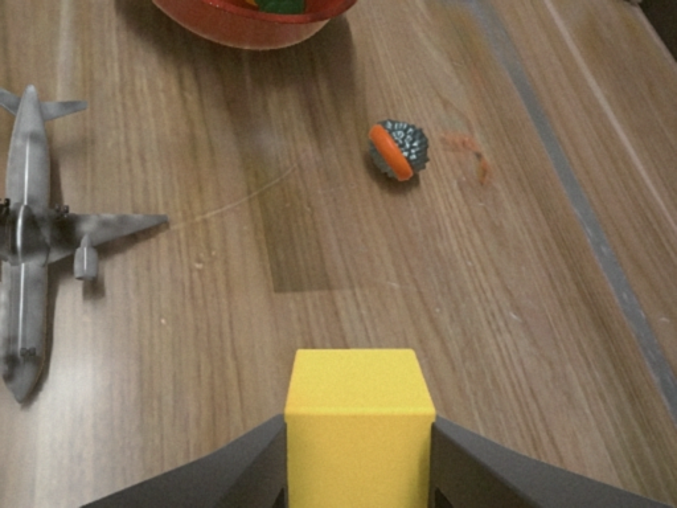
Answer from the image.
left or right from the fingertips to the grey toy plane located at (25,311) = left
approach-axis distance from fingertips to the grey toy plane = 10 cm
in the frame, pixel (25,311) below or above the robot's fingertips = above
